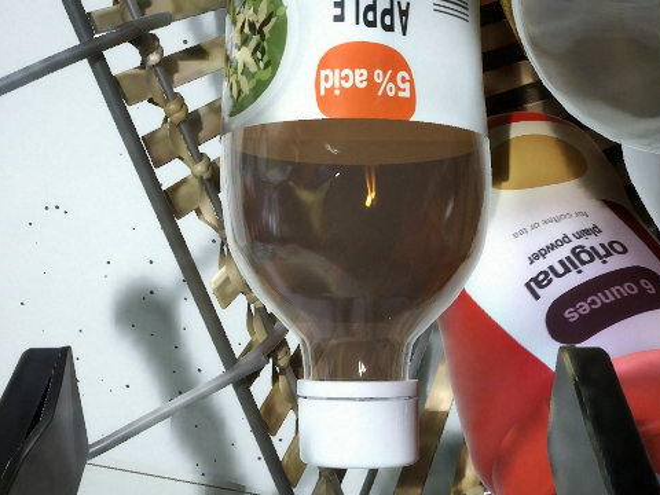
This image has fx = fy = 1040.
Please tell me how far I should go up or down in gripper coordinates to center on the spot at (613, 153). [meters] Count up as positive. -0.052
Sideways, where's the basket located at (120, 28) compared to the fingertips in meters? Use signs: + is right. -0.049
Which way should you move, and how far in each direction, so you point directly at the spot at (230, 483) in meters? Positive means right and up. (-0.043, -0.194)
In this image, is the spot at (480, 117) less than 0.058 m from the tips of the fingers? No
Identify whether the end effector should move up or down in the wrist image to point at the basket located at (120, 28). up
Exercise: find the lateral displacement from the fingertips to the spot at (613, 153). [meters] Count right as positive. 0.093
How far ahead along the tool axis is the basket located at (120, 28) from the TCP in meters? 0.103
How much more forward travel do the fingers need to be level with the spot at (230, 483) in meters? 0.170
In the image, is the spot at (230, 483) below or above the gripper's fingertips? Below
